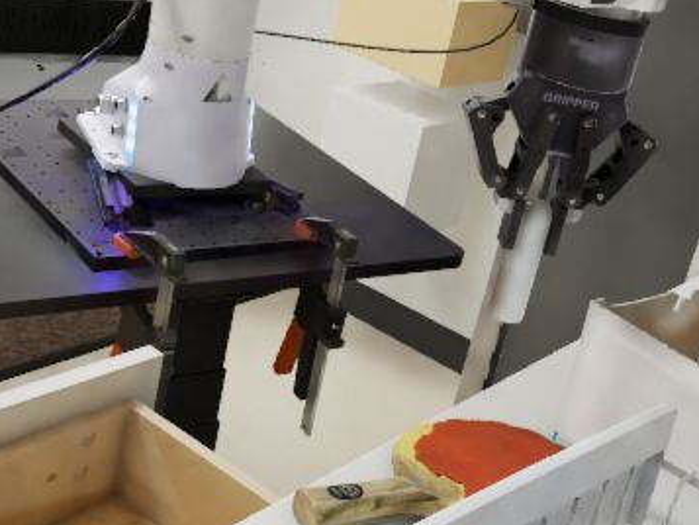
The straight-line distance between the white cylinder at (x=513, y=261) and the spot at (x=435, y=120) is 1.74m.
From the lens, the white cylinder at (x=513, y=261) is about 0.80m away.
Seen from the camera, the spot at (x=435, y=120) lies at a depth of 2.51m.
The z-distance from the camera to the spot at (x=241, y=53) is 1.24m.
The spot at (x=286, y=480) lies at roughly 2.32m from the camera.
Looking at the spot at (x=654, y=508) and the spot at (x=326, y=232), the camera sits closer to the spot at (x=654, y=508).
The spot at (x=235, y=100) is at a depth of 1.27m.
